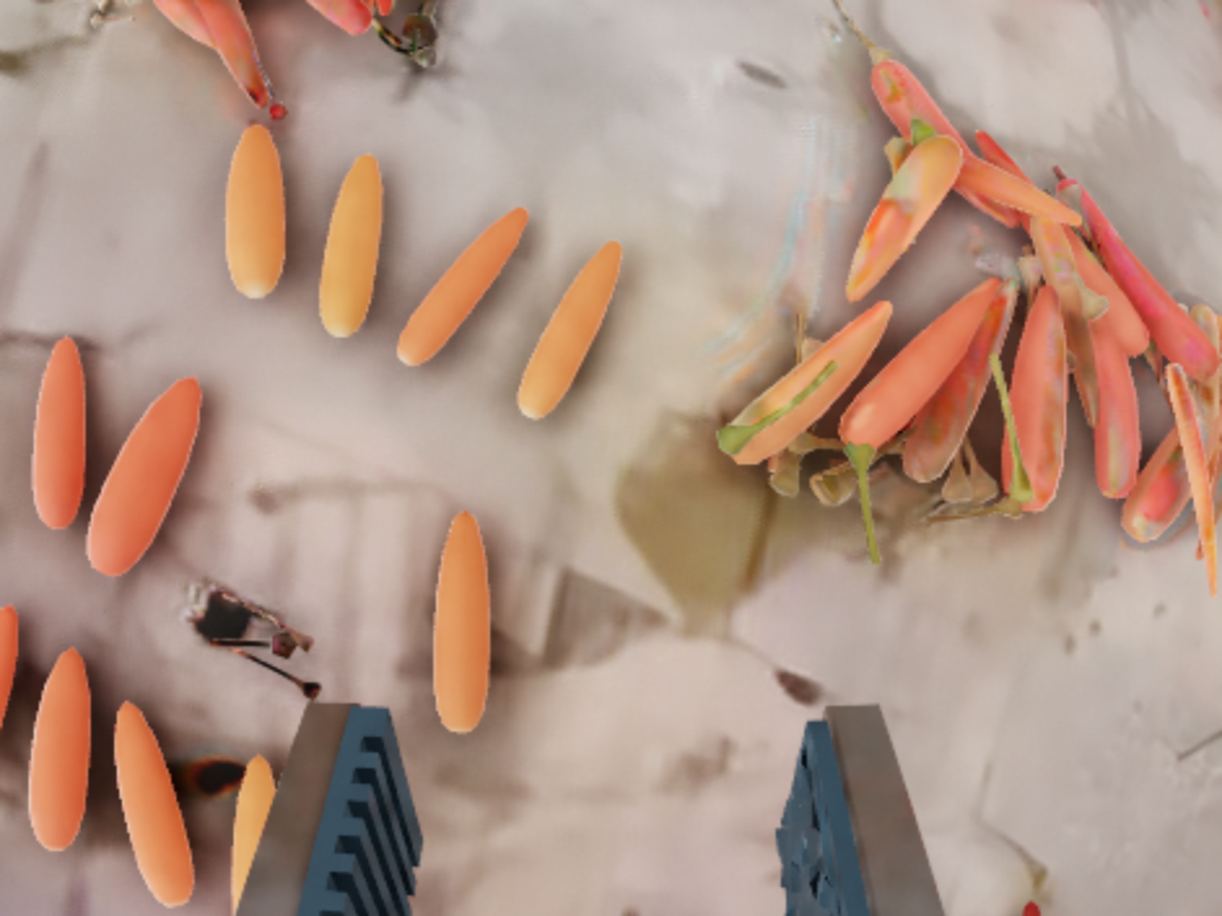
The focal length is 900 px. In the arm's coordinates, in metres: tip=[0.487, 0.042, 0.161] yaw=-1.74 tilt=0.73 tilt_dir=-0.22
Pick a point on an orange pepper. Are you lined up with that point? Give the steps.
Orange pepper: at (151, 797)
Spot straight below the gripper: (583, 704)
Error right in the picture ≈ -0.094 m
Error up in the picture ≈ -0.023 m
Picture right, in the arm's axes = (cos(yaw), sin(yaw)) = (cos(-1.74), sin(-1.74)) = (-0.168, -0.986)
Picture up, in the arm's axes = (-sin(yaw), cos(yaw)) = (0.986, -0.168)
Move = error right · picture right + error up · picture up = -0.094 · (-0.168, -0.986) + (-0.023) · (0.986, -0.168) = (-0.007, 0.097) m
Target = tip + move = (0.487, 0.042) + (-0.007, 0.097) = (0.480, 0.139) m
Length of the move = √((-0.007)² + 0.097²) = 0.097 m
Lined up (within 0.02 m)? 0.097 ≥ 0.02, so no
